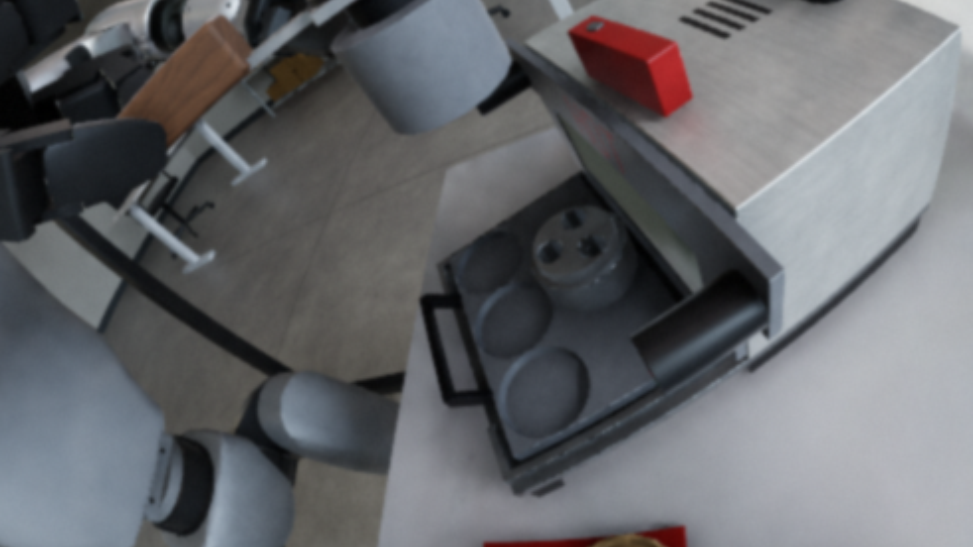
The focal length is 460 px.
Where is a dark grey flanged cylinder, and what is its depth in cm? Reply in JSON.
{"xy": [397, 54], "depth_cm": 11.1}
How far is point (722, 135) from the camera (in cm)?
11.4
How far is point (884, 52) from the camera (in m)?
0.10
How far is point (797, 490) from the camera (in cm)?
13.6
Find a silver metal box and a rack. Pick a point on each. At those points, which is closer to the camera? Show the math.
Silver metal box: pixel (652, 90), depth ~ 12.2 cm
Rack: pixel (532, 306), depth ~ 22.6 cm
Compare the depths: 12.2 < 22.6
Closer: silver metal box
